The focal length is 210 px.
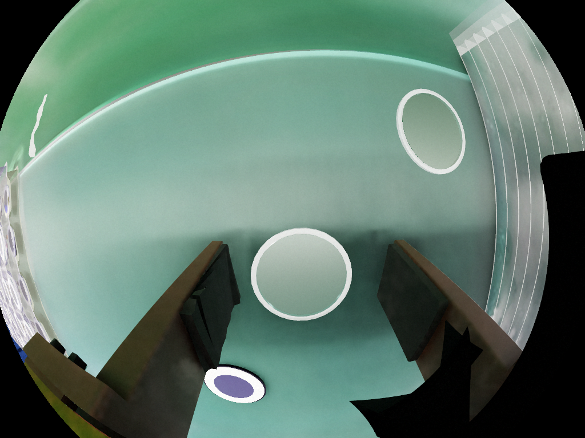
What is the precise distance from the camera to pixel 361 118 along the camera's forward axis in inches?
3.41

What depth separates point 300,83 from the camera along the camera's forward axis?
8.5cm

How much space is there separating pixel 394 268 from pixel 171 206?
102 millimetres

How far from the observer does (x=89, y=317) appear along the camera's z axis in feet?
0.338

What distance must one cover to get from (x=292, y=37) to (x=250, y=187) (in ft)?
0.276

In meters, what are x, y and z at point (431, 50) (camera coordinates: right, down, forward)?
(0.086, -0.105, 0.080)

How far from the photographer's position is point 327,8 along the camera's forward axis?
0.255 ft

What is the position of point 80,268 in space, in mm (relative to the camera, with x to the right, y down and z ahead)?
(-160, 37, 97)

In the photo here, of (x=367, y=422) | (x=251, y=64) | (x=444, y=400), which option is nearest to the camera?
(x=444, y=400)

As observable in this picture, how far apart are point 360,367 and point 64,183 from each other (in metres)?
0.246

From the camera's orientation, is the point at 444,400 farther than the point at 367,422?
No

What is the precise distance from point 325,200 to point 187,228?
6.7cm

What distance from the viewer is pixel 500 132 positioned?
0.242ft

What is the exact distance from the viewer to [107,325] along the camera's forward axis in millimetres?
103

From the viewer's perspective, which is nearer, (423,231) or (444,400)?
(444,400)

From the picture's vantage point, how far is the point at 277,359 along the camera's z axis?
10.3 centimetres

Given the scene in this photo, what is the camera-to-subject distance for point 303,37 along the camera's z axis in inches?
3.20

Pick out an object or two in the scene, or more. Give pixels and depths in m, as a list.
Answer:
- clear disc (316, 271): 0.093 m
